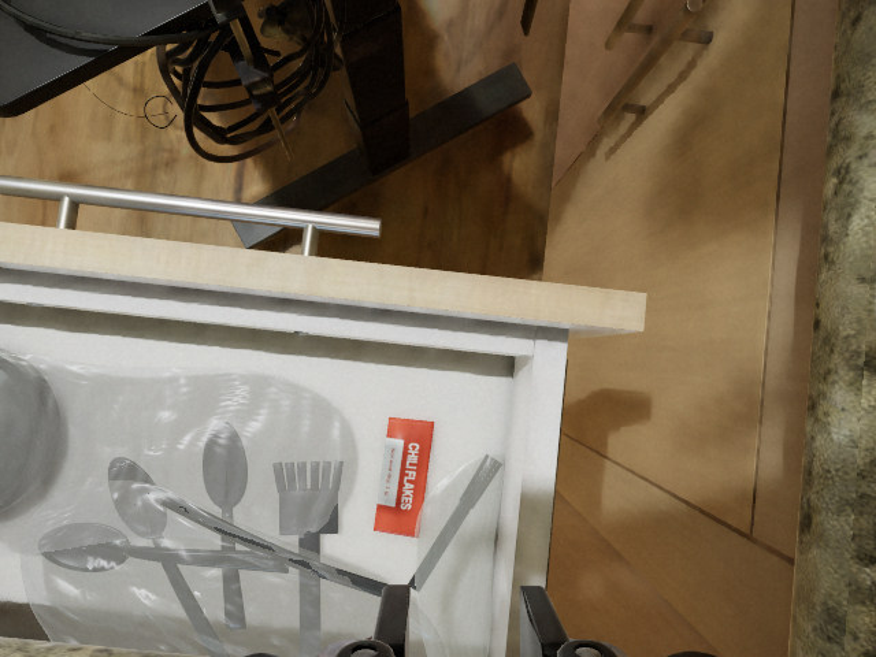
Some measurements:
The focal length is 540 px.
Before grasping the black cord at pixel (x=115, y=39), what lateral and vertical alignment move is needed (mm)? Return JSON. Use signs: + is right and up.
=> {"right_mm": -194, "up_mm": 264}
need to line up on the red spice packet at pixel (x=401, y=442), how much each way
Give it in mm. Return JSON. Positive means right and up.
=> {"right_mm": -29, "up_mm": 30}
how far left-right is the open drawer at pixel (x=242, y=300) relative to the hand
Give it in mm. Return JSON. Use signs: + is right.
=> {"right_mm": -107}
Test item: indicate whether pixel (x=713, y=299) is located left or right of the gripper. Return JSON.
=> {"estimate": "right"}
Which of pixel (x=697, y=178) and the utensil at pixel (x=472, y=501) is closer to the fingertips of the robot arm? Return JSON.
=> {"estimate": "utensil at pixel (x=472, y=501)"}
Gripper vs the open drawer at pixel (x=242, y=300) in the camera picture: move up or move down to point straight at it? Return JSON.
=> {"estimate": "up"}
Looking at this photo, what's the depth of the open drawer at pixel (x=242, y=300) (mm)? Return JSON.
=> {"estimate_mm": 276}
